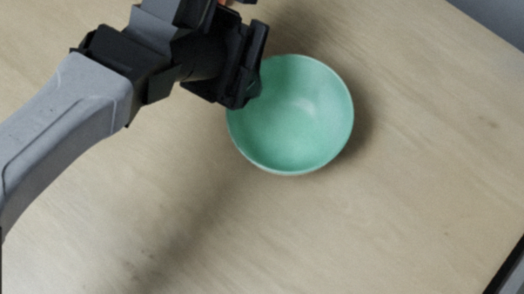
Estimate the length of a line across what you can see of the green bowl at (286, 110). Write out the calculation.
Actual span ≈ 14.6 cm
Opposite edges: (255, 165), (330, 67)
Span in the image = √((330 - 255)² + (165 - 67)²) = 123 px
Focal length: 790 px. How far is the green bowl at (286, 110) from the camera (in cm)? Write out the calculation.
Distance from the camera = focal length × actual span / span in the image = 790 × 14.6 / 123 = 93.8 cm
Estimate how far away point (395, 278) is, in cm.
92.5
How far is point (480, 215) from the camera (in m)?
0.955
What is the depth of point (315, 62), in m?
0.945
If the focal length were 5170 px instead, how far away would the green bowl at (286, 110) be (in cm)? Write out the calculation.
Distance from the camera = focal length × actual span / span in the image = 5170 × 14.6 / 123 = 613.7 cm
